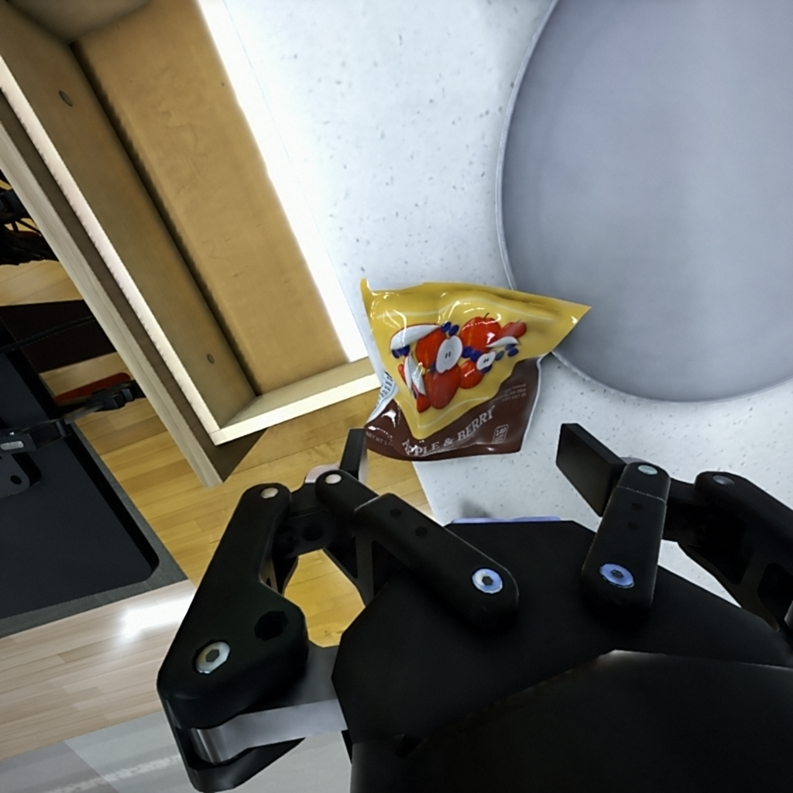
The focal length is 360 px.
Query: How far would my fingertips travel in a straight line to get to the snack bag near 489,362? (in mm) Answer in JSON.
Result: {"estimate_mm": 56}
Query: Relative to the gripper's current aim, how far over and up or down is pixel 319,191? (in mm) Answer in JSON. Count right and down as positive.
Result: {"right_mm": -72, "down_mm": -116}
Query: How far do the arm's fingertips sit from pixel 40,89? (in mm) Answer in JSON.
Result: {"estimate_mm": 383}
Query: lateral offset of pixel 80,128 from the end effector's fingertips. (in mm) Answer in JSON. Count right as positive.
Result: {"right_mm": -276}
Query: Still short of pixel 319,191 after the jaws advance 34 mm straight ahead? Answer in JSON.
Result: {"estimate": true}
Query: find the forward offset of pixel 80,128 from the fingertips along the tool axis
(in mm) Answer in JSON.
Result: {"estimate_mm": 190}
